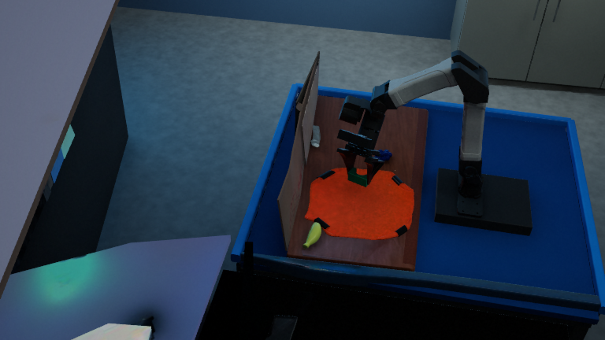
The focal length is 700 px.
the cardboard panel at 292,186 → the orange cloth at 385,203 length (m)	0.30
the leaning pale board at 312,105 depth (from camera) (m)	2.26
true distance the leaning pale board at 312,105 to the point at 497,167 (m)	0.62
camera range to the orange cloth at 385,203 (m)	2.04
